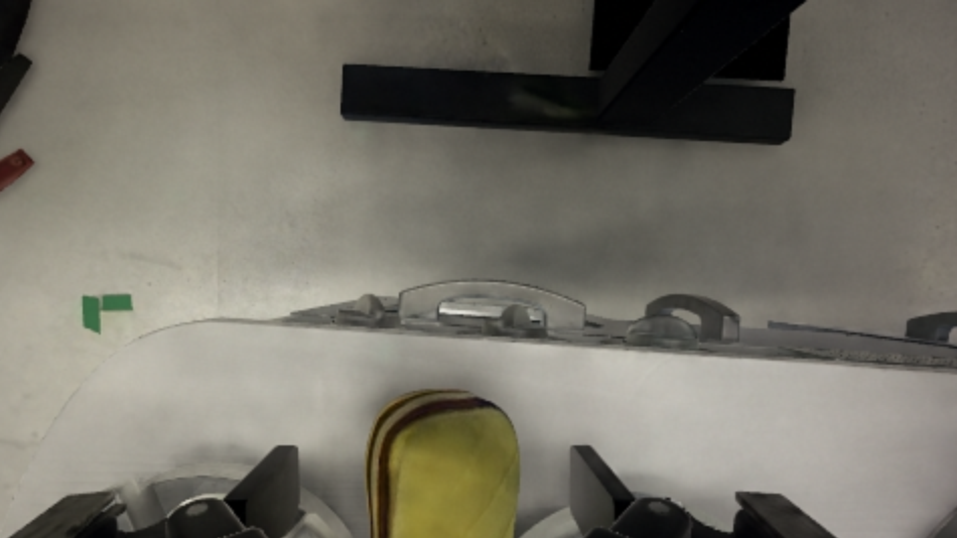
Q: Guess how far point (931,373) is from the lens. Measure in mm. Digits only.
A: 176
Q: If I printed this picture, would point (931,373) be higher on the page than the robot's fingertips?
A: yes
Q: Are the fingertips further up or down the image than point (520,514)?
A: up
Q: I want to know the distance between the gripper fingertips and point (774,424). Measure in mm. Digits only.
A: 139
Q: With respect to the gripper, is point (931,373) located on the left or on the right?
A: right
